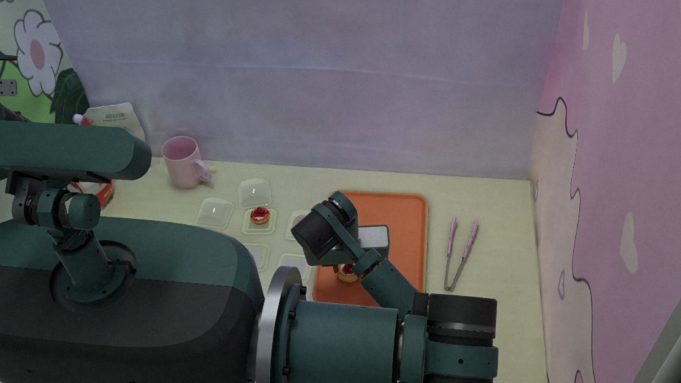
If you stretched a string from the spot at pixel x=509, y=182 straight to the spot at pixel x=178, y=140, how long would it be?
0.75 m
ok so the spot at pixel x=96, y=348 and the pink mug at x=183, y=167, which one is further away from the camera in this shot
the pink mug at x=183, y=167
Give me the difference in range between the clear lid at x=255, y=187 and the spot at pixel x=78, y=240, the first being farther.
0.86 m
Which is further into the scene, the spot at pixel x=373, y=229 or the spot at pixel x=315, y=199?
the spot at pixel x=315, y=199
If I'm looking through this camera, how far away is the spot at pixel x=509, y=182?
1.53 m
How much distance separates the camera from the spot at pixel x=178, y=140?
1.56 m
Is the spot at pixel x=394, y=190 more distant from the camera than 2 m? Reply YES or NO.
NO
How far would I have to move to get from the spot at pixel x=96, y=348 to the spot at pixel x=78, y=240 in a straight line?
0.11 m
